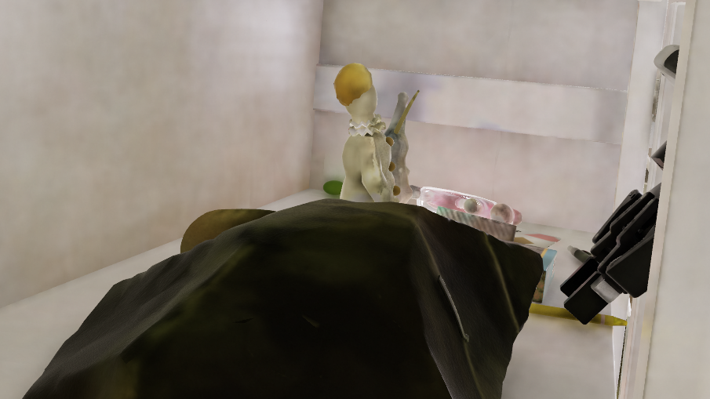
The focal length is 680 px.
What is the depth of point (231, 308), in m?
0.313
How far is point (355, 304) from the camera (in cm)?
31.7
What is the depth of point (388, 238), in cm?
35.3
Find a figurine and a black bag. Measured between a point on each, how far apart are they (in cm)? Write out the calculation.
Figurine: at (364, 136), depth: about 46.9 cm
Black bag: at (198, 354), depth: about 29.1 cm
Difference in the image plane: about 11.8 cm
Depth difference = 46.9 - 29.1 = 17.8 cm
Total distance = sqrt(difference in the image plane^2 + depth difference^2) = sqrt(11.8^2 + 17.8^2) = 21.4 cm
